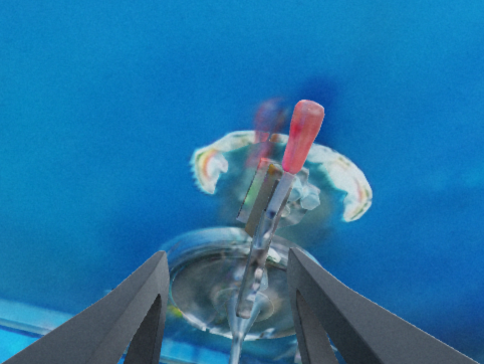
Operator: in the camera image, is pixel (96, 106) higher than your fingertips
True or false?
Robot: True.
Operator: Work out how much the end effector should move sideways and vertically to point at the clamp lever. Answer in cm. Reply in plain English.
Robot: I'd say 3.3 centimetres to the right and 1.6 centimetres up.
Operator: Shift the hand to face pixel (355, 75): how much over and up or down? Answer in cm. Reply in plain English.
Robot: 6.4 centimetres to the right and 5.6 centimetres up.
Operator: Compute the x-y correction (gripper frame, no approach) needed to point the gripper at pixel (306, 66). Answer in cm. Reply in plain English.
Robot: The alignment correction needed for pixel (306, 66) in the end effector's frame is 4.0 centimetres to the right and 6.0 centimetres up.
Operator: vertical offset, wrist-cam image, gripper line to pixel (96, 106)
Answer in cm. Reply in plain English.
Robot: 3.6 centimetres up in the wrist view.
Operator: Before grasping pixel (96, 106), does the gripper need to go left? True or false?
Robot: true
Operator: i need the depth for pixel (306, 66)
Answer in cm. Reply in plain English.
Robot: 14.9 centimetres.
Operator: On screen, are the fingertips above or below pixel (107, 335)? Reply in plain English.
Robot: The fingertips appear above pixel (107, 335) in the picture.
